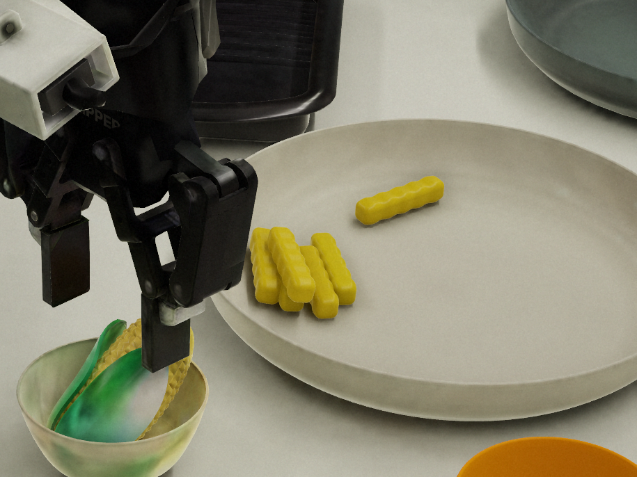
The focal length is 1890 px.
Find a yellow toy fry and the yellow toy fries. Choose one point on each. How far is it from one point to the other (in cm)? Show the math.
Yellow toy fry: pixel (399, 199), depth: about 100.2 cm
Yellow toy fries: pixel (264, 265), depth: about 93.4 cm
Gap across the image: about 7.8 cm
Depth gap = 100.2 - 93.4 = 6.8 cm
Total distance = sqrt(gap across the image^2 + depth gap^2) = sqrt(7.8^2 + 6.8^2) = 10.3 cm
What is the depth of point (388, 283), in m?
0.951
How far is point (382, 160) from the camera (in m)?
1.034
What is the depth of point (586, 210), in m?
1.005
